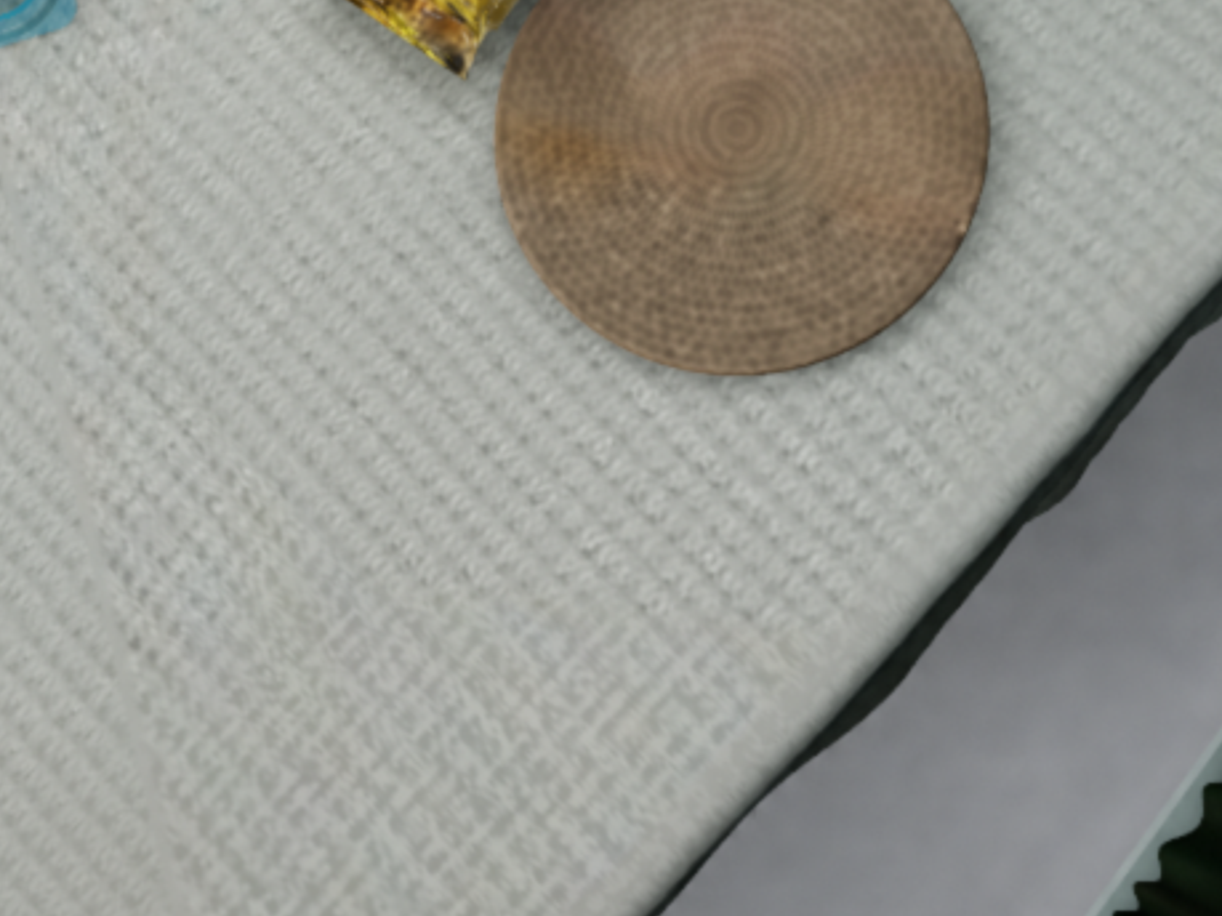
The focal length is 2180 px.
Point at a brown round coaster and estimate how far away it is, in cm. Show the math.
Pixel: (821, 121)
Edge pixels: (492, 134), (990, 134)
Size in pixels = 990 − 492 = 498 px
Physical size ≈ 16.4 cm
Depth = focal length × physical size ÷ size in pixels = 2180 × 16.4 ÷ 498 = 71.8 cm
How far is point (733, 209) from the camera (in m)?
0.718
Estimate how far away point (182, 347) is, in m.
0.741
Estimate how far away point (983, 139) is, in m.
0.712
